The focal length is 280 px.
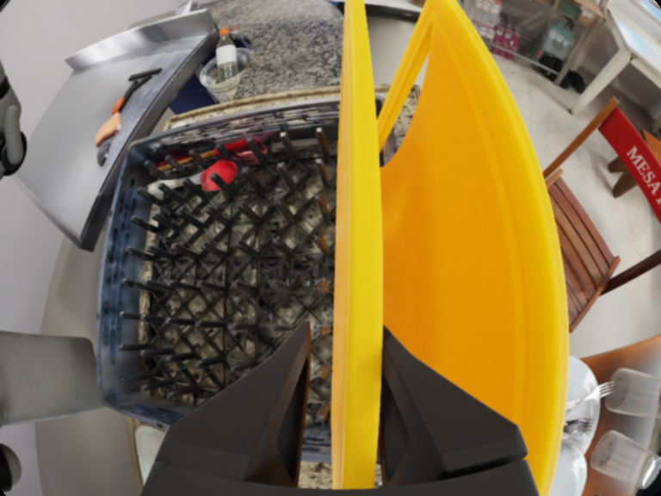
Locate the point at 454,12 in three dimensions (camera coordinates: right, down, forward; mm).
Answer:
(87, -165, 135)

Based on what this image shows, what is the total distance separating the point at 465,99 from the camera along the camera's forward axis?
0.14 m

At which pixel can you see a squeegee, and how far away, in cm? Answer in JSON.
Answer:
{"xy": [121, 102], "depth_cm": 62.5}

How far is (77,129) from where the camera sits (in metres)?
0.68

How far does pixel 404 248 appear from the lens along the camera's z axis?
0.26 m

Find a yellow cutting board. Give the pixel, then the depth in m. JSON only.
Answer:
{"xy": [365, 280], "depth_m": 0.089}

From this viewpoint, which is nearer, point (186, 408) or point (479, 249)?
point (479, 249)

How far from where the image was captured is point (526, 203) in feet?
0.34

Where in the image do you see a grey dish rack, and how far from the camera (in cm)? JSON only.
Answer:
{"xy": [114, 367], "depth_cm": 35.3}

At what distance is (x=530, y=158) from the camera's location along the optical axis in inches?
4.00

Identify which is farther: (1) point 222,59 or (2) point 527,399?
(1) point 222,59

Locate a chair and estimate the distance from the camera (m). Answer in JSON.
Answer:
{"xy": [595, 261], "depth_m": 0.563}

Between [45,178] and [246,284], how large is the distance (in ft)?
3.54

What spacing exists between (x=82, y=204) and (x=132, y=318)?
1.553 ft

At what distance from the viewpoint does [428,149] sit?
0.20 meters

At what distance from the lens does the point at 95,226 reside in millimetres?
521

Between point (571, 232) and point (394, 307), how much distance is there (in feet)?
2.31

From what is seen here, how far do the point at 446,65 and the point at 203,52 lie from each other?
788 mm

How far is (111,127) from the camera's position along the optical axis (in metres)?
0.60

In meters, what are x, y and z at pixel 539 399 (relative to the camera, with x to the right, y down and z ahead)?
(0.088, 0.064, 0.083)

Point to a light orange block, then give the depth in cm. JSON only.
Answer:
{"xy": [104, 133], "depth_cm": 59.7}

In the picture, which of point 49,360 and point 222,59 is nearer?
point 49,360
